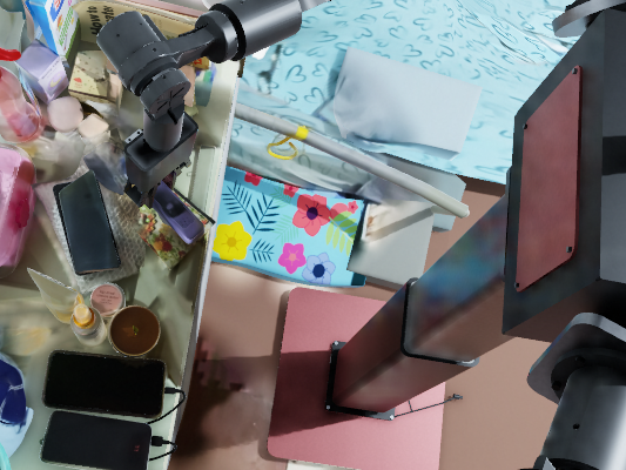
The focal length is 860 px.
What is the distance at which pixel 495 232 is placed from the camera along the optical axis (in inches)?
47.71

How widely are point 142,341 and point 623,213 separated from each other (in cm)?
67.8

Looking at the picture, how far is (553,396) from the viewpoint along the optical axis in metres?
0.96

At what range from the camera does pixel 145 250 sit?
4.288 feet

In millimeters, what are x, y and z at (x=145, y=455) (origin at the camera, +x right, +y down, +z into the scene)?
(-234, 307, 1196)

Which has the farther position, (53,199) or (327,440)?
(327,440)

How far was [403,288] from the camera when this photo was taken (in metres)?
1.69

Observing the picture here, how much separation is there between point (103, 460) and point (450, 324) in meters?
0.58

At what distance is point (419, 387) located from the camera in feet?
6.23

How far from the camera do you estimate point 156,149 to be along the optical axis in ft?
3.56

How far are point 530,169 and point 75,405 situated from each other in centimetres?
70.4

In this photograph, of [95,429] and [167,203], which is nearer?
[95,429]

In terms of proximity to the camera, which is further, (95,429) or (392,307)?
(392,307)

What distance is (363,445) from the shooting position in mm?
2295

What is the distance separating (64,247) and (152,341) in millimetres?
199

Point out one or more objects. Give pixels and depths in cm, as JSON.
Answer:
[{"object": "dark blue-grey slab", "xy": [94, 233], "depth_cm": 126.4}, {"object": "bubble wrap sheet", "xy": [125, 221], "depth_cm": 130.4}, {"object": "black smartphone", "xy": [145, 385], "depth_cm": 123.8}, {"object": "small patterned box", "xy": [93, 85], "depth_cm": 134.1}]

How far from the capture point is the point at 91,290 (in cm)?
127.3

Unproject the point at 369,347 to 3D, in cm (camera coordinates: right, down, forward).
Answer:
(12.7, 25.3, 192.6)
